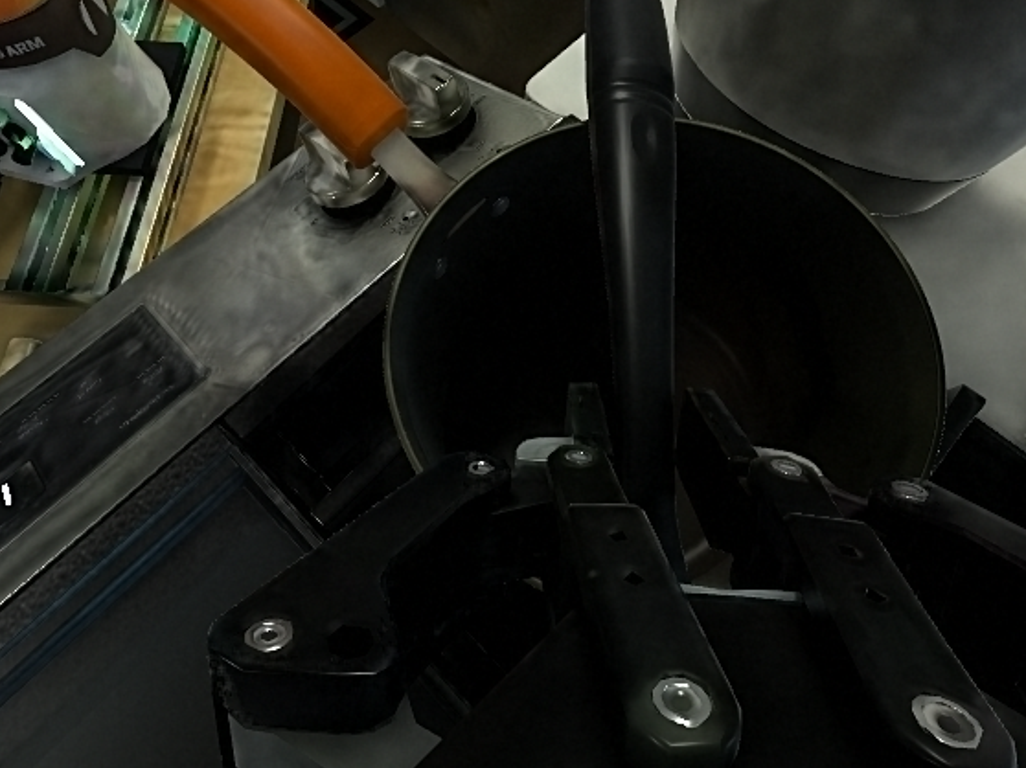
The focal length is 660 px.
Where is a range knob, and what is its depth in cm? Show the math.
Position in the image: (442, 101)
Edges: (423, 58), (443, 133)
Apparent span = √((443 - 423)² + (133 - 58)²) = 78 px
Real span ≈ 4.4 cm
Depth = focal length · real span / apparent span = 660 · 4.4 / 78 = 37.2 cm
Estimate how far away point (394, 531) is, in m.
0.099
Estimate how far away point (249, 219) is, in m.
0.413
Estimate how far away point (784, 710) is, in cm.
7.3
